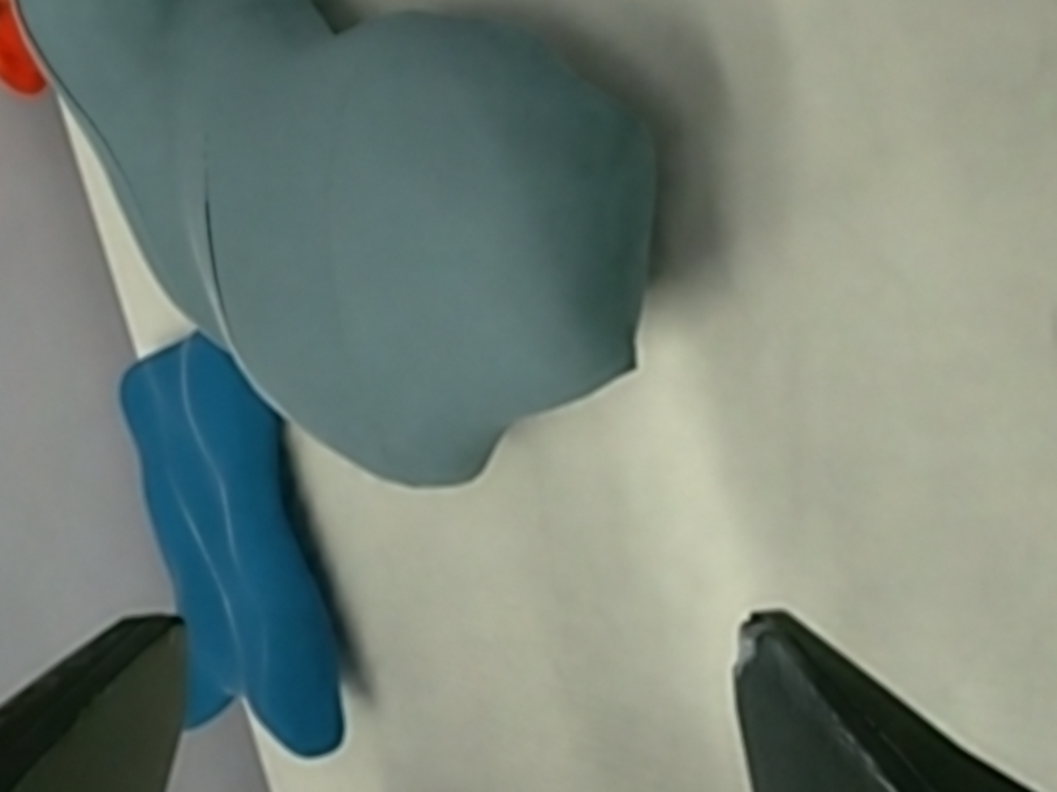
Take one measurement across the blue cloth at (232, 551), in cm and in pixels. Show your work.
Actual span ≈ 23.8 cm
Edges: (190, 333), (267, 731)
Apparent span = √((267 - 190)² + (731 - 333)²) = 405 px
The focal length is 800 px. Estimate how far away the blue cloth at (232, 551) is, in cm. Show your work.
Depth = focal length · actual span / apparent span = 800 · 23.8 / 405 = 47.0 cm
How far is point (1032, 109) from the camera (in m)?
0.15
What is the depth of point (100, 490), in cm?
68.4
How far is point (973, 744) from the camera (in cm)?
19.7
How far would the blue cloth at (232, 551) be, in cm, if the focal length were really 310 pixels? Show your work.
Depth = focal length · actual span / apparent span = 310 · 23.8 / 405 = 18.2 cm
